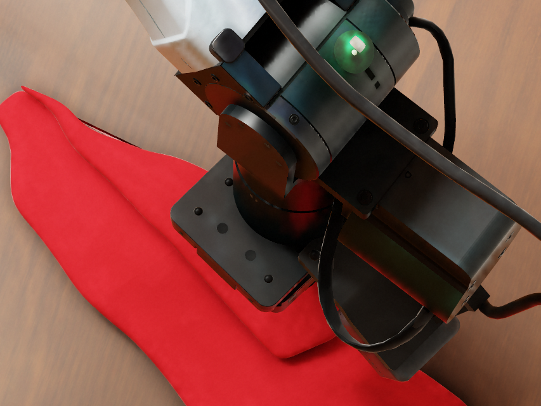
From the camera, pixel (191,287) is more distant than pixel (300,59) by 1 foot.
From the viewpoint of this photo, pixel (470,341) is 4 feet away.
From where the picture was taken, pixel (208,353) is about 4 feet away.
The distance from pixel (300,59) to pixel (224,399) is 1 foot.
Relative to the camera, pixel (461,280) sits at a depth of 3 feet.
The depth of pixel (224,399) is 4 feet.
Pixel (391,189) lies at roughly 3 feet from the camera.
